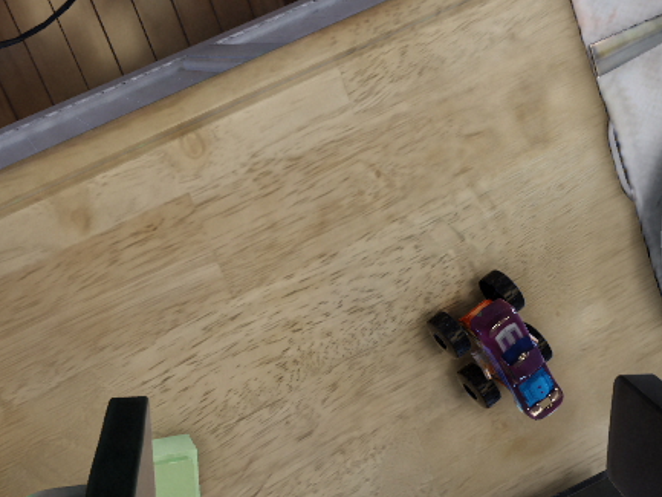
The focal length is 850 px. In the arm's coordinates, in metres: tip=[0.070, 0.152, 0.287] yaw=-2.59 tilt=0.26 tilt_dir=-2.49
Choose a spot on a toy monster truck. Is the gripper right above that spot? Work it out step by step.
Toy monster truck: pixel (497, 358)
Spot straight below the gripper: (130, 189)
Gap right in the picture: about 0.189 m
Gap up in the picture: about -0.101 m
Picture right, in the arm's axes = (cos(yaw), sin(yaw)) = (cos(-2.59), sin(-2.59)) = (-0.852, -0.524)
Picture up, in the arm's axes = (-sin(yaw), cos(yaw)) = (0.524, -0.852)
Move = gap right * picture right + gap up * picture up = 0.189 * (-0.852, -0.524) + (-0.101) * (0.524, -0.852) = (-0.214, -0.013) m
Target = tip + move = (0.070, 0.152) + (-0.214, -0.013) = (-0.144, 0.139) m
Length of the move = sqrt((-0.214)^2 + (-0.013)^2) = 0.214 m
Lined up (within 0.02 m)? 0.214 >= 0.02, so no
